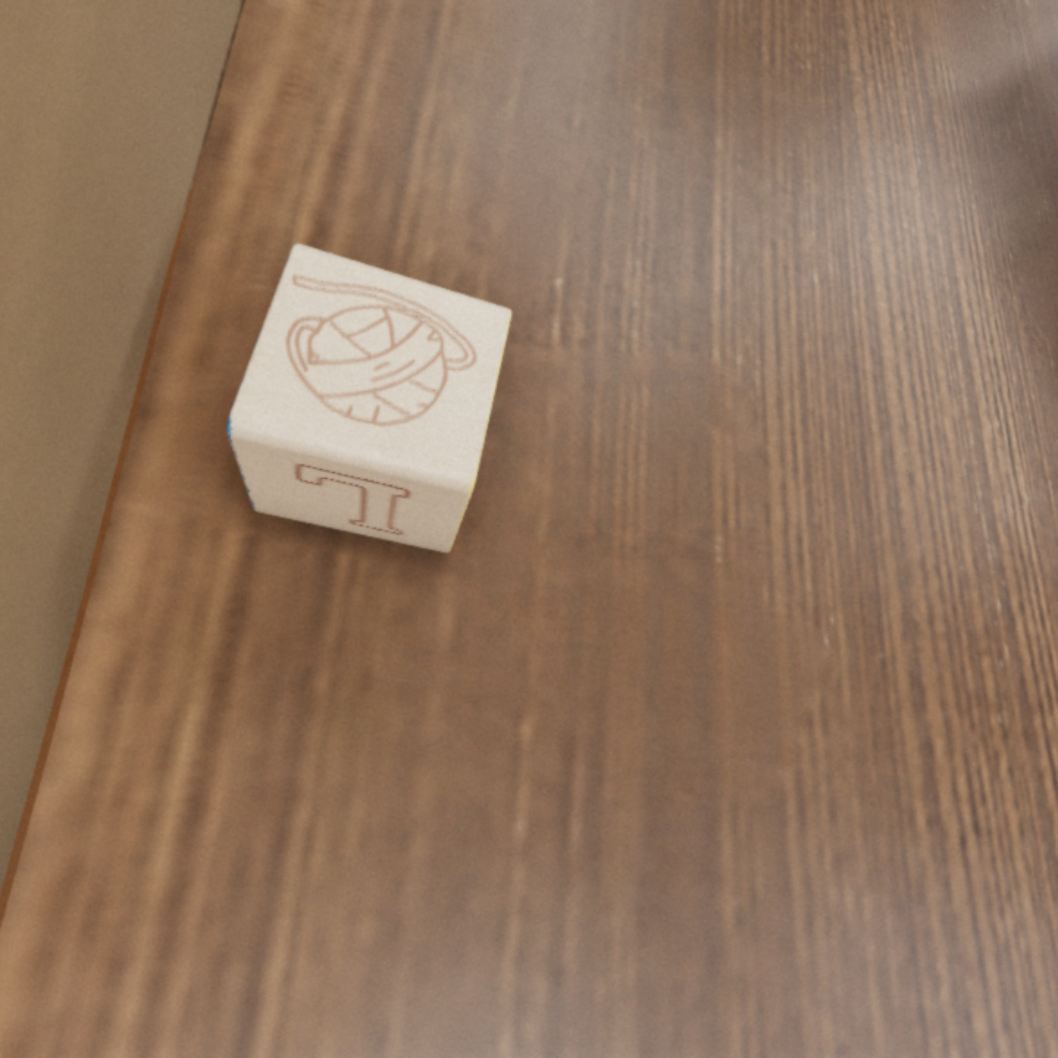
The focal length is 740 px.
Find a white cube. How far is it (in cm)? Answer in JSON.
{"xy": [391, 393], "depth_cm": 9.5}
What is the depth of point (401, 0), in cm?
15.8
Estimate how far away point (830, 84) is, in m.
0.198
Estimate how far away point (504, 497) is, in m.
0.128
